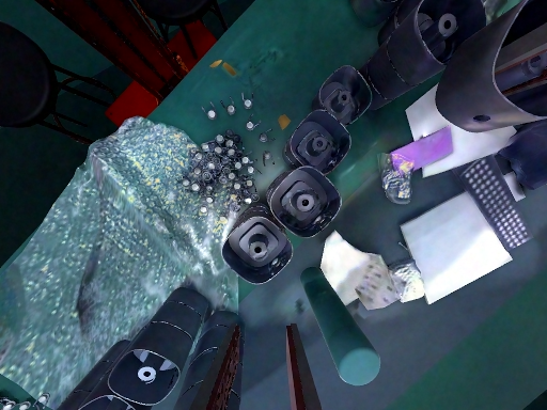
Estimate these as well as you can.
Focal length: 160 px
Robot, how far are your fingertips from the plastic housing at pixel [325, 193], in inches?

7.8

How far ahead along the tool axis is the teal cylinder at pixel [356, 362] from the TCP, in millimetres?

96

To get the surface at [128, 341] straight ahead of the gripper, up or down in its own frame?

down

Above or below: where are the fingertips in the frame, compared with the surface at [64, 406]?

above

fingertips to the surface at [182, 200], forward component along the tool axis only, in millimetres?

196

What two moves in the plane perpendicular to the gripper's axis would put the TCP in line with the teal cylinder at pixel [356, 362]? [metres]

right by 0.101 and down by 0.085

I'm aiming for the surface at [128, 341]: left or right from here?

left

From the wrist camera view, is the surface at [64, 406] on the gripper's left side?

yes

